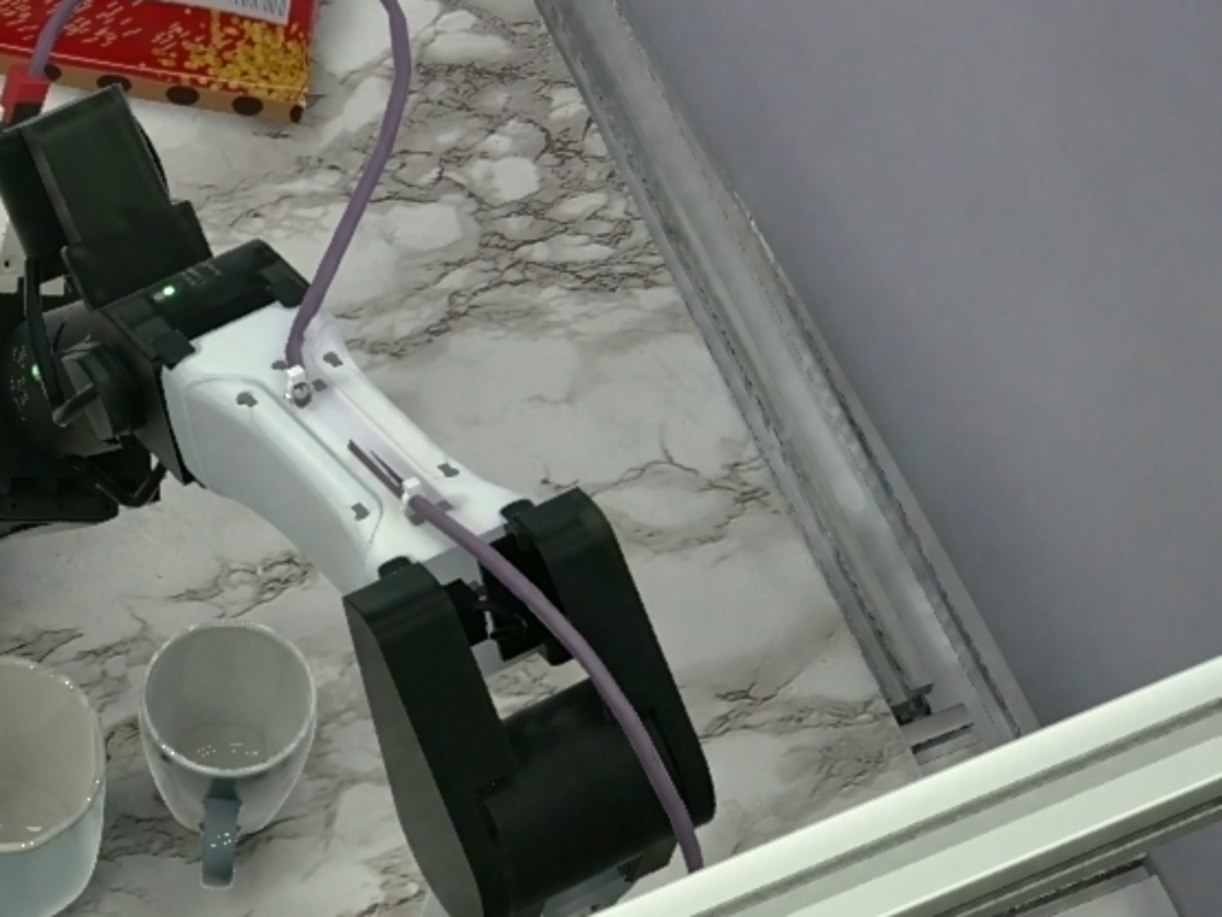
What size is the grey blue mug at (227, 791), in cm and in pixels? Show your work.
True size ≈ 10.7 cm
Edge pixels: (227, 617), (227, 888)
Apparent size = 888 - 617 = 271 px
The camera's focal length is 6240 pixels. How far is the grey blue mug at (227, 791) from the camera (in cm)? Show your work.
Distance = focal length × true size / apparent size = 6240 × 10.7 / 271 = 246.4 cm
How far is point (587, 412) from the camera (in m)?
2.61
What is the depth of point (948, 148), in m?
2.46
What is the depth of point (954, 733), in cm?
257.2
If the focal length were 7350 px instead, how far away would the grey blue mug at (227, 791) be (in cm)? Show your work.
Distance = focal length × true size / apparent size = 7350 × 10.7 / 271 = 290.2 cm
